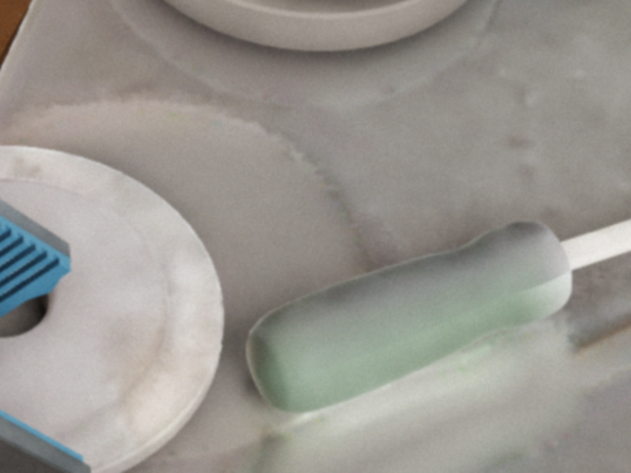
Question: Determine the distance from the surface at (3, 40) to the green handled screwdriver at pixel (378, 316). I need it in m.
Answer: approx. 0.748 m

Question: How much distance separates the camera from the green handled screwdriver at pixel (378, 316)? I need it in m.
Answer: approx. 0.779 m

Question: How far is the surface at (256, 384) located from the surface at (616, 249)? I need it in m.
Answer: approx. 0.098 m

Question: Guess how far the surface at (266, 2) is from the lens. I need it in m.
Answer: approx. 0.858 m

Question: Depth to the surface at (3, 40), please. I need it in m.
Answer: approx. 1.502 m

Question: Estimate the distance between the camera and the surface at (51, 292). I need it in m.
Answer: approx. 0.797 m

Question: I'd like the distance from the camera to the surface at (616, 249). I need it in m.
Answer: approx. 0.816 m

